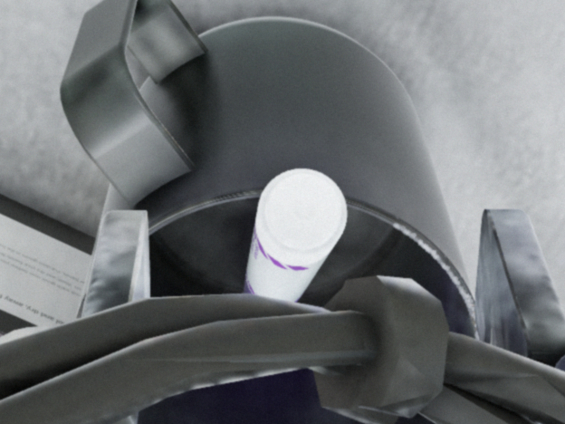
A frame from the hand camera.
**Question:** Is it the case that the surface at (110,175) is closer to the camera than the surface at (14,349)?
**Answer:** No

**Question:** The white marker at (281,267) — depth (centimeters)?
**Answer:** Measured from the camera, the white marker at (281,267) is 21.5 cm away.

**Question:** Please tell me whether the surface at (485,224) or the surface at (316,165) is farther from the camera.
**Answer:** Comparing the surface at (316,165) and the surface at (485,224), the more distant object is the surface at (316,165).

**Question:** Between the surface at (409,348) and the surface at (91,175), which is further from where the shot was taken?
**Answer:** Ranking the surface at (91,175) and the surface at (409,348) by depth, the farther comes out as the surface at (91,175).

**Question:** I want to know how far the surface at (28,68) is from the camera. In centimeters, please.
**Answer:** The image puts the surface at (28,68) at a depth of 33.0 cm.

